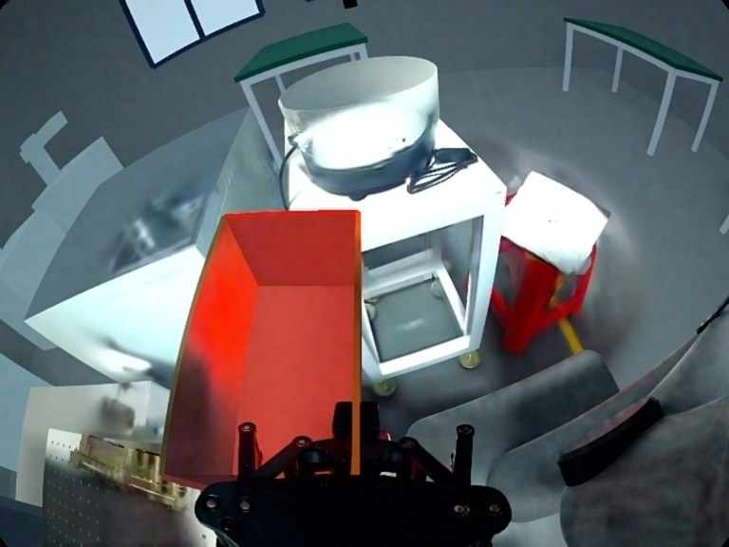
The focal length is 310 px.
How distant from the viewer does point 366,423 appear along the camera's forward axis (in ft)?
0.372

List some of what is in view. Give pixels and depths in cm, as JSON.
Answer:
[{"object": "dark looped cable", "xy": [439, 157], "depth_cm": 48.6}, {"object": "jig", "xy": [96, 455], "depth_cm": 24.6}]

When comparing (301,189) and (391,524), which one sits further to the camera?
(301,189)

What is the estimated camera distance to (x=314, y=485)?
0.077m

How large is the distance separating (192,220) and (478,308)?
637 mm

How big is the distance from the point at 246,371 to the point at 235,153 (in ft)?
1.967

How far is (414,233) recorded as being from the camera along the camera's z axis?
1.548 ft

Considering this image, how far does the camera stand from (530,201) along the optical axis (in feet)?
2.678

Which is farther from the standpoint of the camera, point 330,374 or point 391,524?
point 330,374

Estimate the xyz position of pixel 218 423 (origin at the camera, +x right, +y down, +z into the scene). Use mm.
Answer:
(-89, 92, 160)

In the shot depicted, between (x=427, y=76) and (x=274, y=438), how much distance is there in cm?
57.5

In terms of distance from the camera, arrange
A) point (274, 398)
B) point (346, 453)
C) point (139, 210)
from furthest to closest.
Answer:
point (139, 210) > point (274, 398) > point (346, 453)

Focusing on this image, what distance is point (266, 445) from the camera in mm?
179

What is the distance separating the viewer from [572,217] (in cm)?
74.7

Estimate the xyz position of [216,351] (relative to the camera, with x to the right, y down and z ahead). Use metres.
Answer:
(-0.089, 0.047, 0.169)

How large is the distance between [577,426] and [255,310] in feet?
1.771

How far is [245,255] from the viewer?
0.711 ft

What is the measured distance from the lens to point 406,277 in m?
1.114
